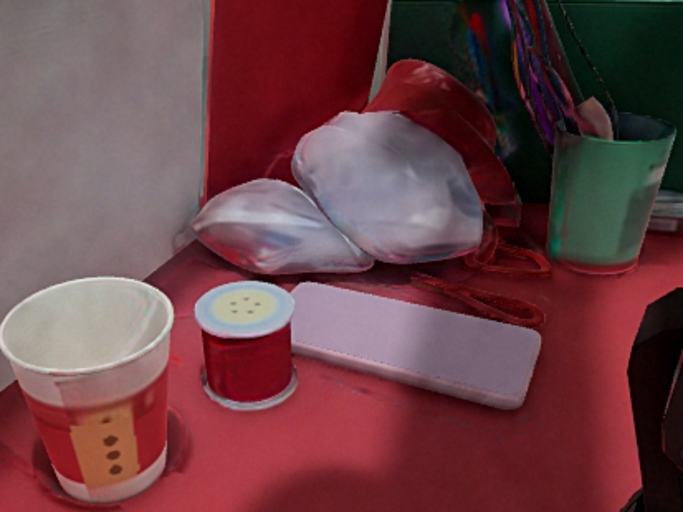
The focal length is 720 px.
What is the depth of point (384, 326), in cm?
41.1
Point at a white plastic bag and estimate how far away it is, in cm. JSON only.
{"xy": [346, 215], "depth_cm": 45.3}
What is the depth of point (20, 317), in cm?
30.8
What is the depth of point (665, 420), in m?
0.117
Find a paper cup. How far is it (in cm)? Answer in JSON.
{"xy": [91, 402], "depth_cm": 27.8}
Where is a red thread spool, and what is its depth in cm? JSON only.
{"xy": [257, 326], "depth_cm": 34.7}
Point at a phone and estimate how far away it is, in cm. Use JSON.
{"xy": [473, 374], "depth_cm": 36.9}
